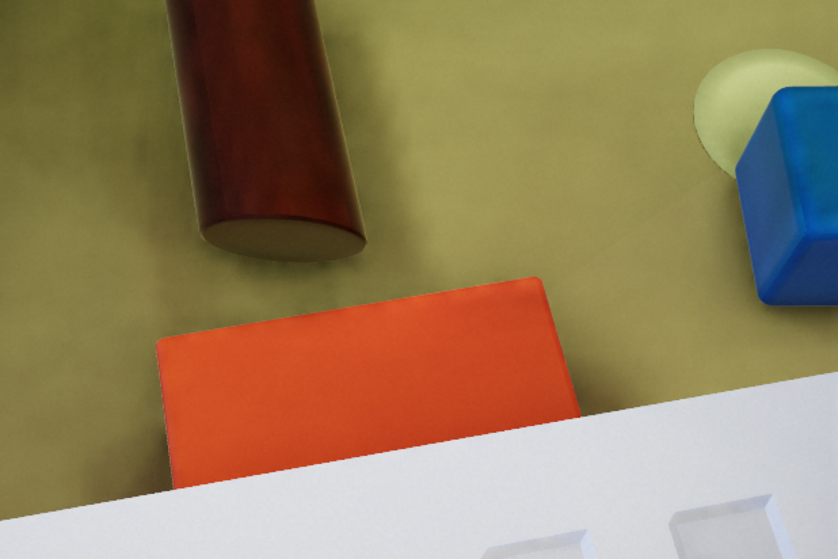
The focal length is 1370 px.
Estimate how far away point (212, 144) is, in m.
0.23
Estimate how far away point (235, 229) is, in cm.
22.9
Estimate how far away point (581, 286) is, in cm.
24.5
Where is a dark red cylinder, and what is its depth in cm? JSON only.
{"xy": [232, 40], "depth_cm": 23.9}
